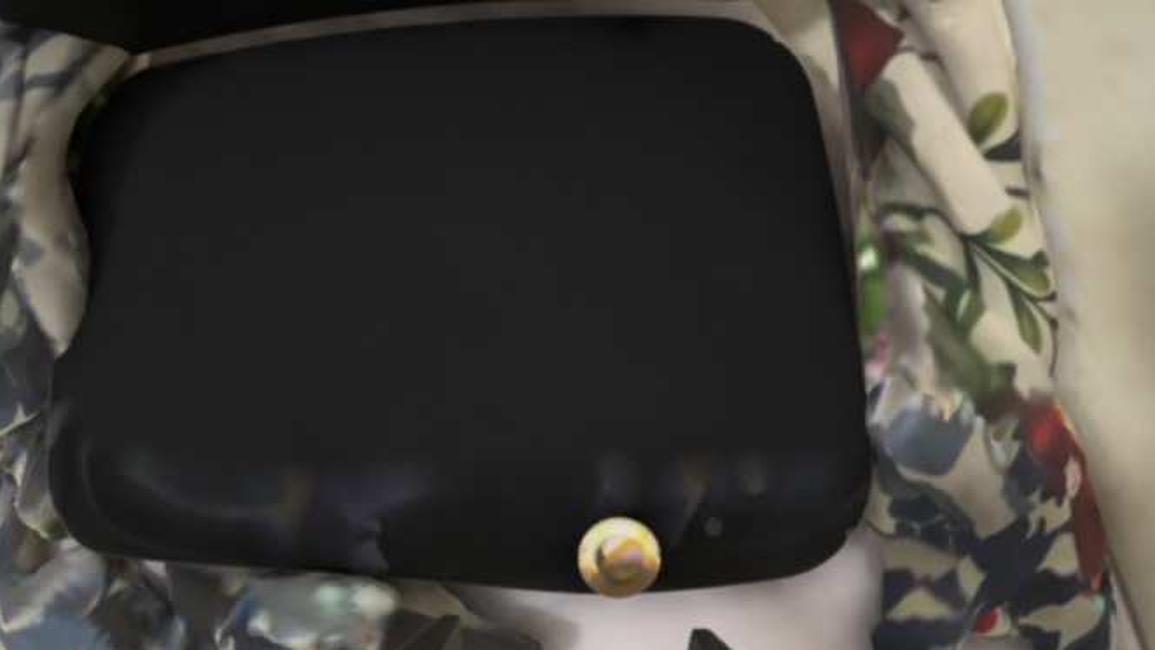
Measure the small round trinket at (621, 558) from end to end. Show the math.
True size: about 1.8 cm
Opposite edges: (578, 558), (660, 558)
Apparent size = 660 - 578 = 82 px
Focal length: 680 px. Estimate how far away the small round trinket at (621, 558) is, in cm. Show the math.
Distance from the camera = focal length * true size / apparent size = 680 * 1.8 / 82 = 14.9 cm
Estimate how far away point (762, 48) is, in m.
0.18
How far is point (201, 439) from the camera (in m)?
0.15
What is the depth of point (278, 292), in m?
0.16
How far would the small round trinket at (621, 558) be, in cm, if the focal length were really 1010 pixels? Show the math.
Distance from the camera = focal length * true size / apparent size = 1010 * 1.8 / 82 = 22.2 cm
